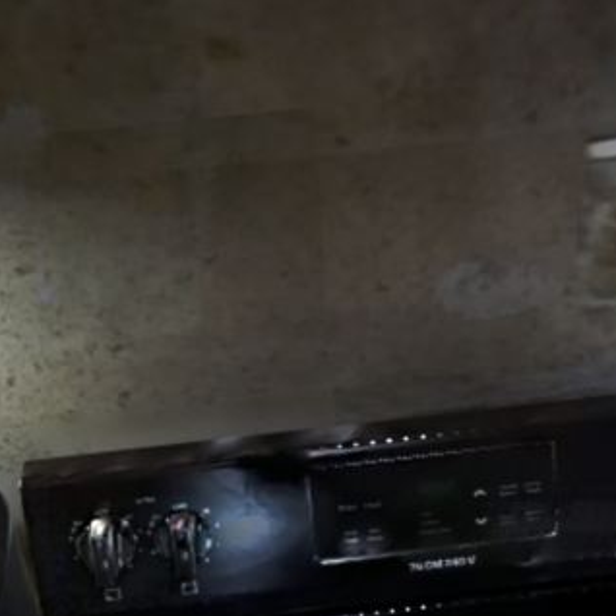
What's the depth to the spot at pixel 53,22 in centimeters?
89 centimetres
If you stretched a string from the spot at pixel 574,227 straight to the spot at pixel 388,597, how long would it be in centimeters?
40 centimetres
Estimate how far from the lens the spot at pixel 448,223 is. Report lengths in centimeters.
101 centimetres
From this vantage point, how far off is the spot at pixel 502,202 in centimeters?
100 centimetres
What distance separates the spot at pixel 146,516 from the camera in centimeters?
97 centimetres
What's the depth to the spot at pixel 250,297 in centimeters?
102 centimetres
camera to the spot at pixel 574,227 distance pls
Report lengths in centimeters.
102 centimetres
